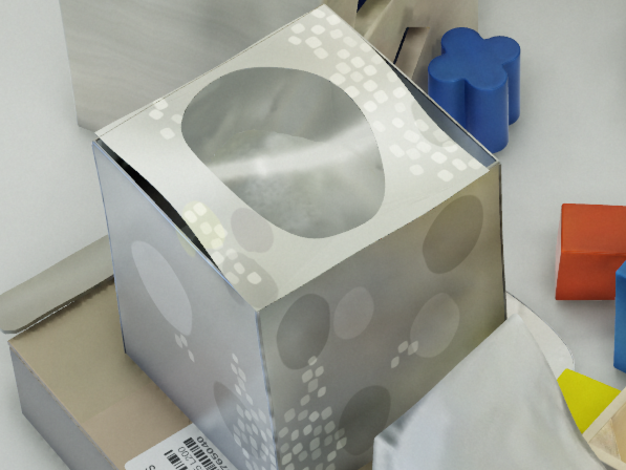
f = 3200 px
> Which sits in front relative to the camera, the spot at pixel (347, 251) or the red block located at (582, 264)?
the spot at pixel (347, 251)
> Say which is nearer to the lens: the spot at pixel (82, 249) or the grey tissue box located at (245, 177).
the grey tissue box located at (245, 177)
> How much distance separates the camera from the spot at pixel (24, 403)? Roughly is fine.
1.3 metres
